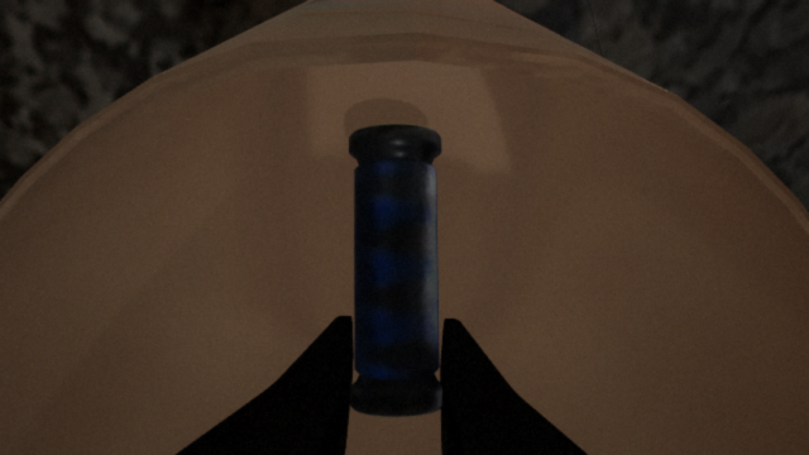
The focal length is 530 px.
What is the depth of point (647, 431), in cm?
8.5
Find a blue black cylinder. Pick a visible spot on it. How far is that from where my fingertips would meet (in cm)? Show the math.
Where the fingertips would meet: pixel (397, 339), depth: about 11.4 cm
Blue black cylinder: pixel (382, 324), depth: about 10.5 cm
Ahead = object depth - fingertip depth = 10.5 - 11.4 = -0.9 cm
Right of the fingertips: about -0.3 cm
Down from the fingertips: about -0.5 cm
Straight-line distance = sqrt(ahead^2 + right^2 + down^2) = sqrt((-0.9)^2 + (-0.3)^2 + (-0.5)^2) = 1.1 cm
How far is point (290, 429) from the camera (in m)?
0.066
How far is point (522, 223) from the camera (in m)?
0.139
